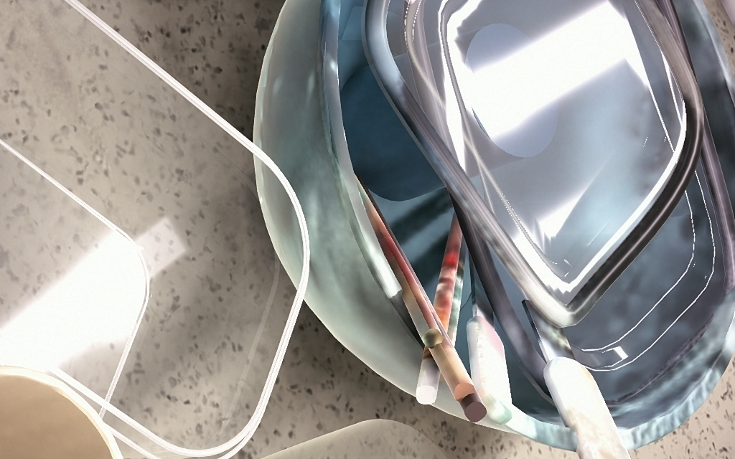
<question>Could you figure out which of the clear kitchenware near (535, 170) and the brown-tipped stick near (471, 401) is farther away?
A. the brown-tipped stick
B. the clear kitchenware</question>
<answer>B</answer>
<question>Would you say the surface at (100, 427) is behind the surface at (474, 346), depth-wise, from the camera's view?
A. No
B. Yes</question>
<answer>A</answer>
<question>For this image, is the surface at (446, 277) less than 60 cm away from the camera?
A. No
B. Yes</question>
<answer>A</answer>
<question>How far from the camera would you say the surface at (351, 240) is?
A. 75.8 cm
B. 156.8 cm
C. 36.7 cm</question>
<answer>A</answer>
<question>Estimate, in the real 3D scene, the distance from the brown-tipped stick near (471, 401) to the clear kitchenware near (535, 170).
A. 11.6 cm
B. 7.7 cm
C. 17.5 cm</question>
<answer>C</answer>
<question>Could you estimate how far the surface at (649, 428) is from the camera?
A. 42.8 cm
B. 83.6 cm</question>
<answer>B</answer>
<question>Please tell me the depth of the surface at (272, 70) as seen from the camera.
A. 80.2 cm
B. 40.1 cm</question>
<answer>A</answer>
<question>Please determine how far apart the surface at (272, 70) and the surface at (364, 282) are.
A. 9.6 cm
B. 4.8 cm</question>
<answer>A</answer>
